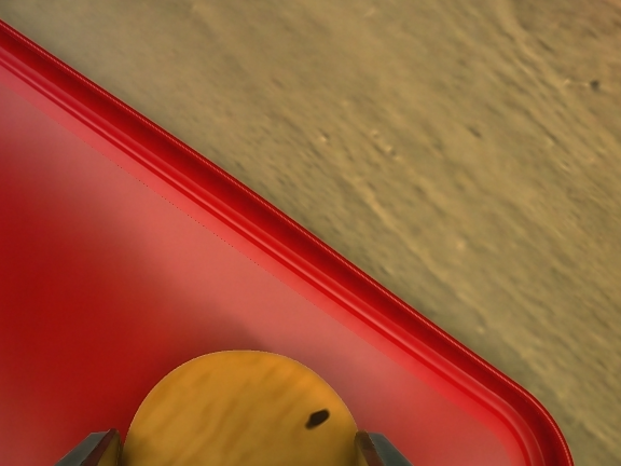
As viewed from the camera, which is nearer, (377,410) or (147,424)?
(147,424)

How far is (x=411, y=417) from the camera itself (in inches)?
6.83

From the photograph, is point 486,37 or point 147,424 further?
point 486,37

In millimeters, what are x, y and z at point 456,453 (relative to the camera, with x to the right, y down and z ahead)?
(31, 46, 173)

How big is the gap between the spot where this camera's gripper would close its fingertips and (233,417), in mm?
1

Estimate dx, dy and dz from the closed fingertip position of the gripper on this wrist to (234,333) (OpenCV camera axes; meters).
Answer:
(-0.004, -0.010, 0.036)

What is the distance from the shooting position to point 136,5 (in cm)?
19.0

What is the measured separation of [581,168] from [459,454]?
0.069 meters

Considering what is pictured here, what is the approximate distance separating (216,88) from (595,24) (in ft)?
0.296

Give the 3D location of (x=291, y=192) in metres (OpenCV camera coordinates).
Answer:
(-0.004, -0.009, 0.183)

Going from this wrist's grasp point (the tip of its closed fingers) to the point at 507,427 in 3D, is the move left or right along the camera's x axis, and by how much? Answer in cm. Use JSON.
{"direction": "right", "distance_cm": 5.4}

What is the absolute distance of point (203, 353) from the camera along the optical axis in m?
0.174

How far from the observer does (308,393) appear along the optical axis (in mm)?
143

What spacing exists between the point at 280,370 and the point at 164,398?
0.021 metres

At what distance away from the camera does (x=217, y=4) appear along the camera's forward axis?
0.191 m

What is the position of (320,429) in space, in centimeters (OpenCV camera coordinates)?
(0.2, 3.4, 14.1)

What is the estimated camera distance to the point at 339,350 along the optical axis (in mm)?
176

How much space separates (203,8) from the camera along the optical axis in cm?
19.1

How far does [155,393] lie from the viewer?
144 mm

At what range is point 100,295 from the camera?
0.576 ft

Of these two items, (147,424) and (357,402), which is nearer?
(147,424)

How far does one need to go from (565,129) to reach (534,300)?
0.040m

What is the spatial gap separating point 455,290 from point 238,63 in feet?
0.235
